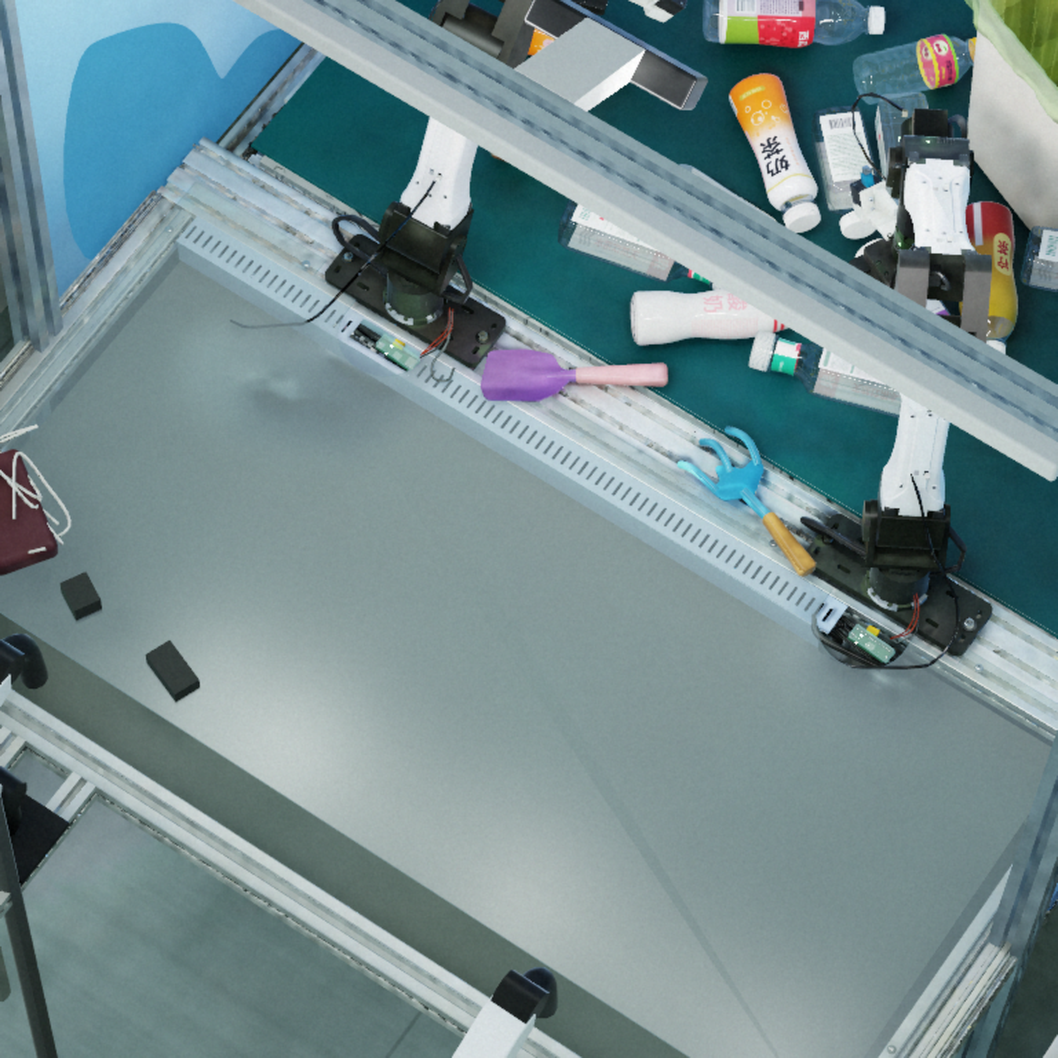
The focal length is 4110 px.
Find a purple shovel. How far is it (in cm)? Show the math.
Pixel: (521, 383)
Edges: (482, 375), (668, 375)
Size in the image = 668 − 482 = 186 px
Physical size ≈ 20.0 cm
Distance from the camera = focal length × physical size ÷ size in the image = 4110 × 20.0 ÷ 186 = 441.9 cm
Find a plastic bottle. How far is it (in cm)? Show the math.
Pixel: (781, 161)
Edges: (753, 152), (796, 136)
Size in the image = √((796 − 753)² + (152 − 136)²) = 46 px
Physical size ≈ 5.0 cm
Distance from the camera = focal length × physical size ÷ size in the image = 4110 × 5.0 ÷ 46 = 446.7 cm
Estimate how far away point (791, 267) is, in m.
3.365
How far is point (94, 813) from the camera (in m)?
5.022
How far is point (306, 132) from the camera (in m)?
4.580
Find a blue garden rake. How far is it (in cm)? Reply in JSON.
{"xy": [745, 482], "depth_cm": 437.1}
